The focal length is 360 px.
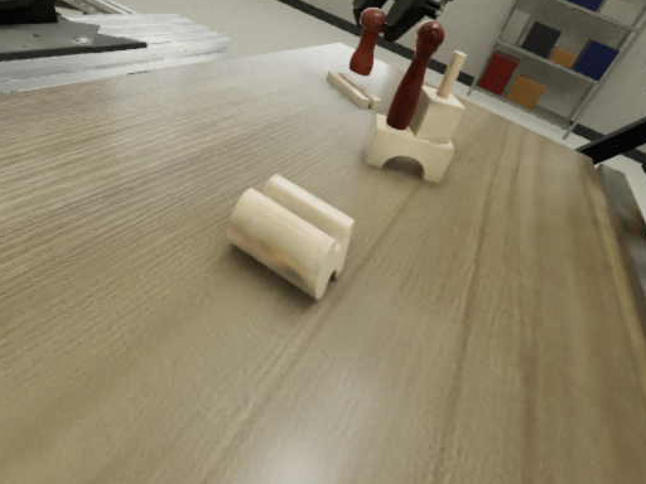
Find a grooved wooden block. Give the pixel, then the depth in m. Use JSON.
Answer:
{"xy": [304, 257], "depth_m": 0.151}

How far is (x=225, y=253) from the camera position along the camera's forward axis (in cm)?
17.8

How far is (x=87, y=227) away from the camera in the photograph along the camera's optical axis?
0.172 metres

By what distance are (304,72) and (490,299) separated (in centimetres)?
32.7

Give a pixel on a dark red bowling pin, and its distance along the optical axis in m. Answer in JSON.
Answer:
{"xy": [396, 117], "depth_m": 0.263}

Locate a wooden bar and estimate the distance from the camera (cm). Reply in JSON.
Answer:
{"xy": [334, 81], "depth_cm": 39.4}

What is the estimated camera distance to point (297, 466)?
0.116 m

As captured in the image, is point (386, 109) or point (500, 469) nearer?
point (500, 469)

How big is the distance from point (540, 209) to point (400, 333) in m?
0.218

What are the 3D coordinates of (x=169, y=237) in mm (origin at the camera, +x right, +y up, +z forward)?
(-70, 2, 178)

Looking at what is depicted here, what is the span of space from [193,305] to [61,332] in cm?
4.2

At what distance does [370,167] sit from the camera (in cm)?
28.1

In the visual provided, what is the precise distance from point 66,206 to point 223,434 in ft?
0.425

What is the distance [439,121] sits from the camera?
0.852 ft

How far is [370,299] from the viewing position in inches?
6.97

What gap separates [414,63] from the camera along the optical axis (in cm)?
24.3

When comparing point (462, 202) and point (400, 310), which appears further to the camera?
point (462, 202)

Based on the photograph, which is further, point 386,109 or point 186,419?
point 386,109

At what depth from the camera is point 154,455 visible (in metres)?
0.112

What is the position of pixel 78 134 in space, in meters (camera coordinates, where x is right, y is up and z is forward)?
(-0.137, 0.062, 0.223)

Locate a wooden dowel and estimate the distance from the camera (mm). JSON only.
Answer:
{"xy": [449, 72], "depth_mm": 248}
